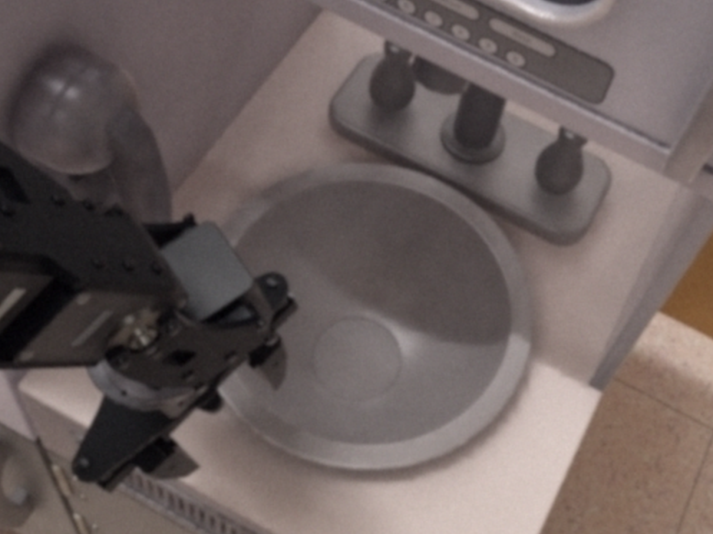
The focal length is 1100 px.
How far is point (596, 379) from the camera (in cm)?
55.9
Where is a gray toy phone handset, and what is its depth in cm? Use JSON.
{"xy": [68, 108], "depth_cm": 39.7}
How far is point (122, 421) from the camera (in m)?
0.405
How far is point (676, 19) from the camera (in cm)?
33.6
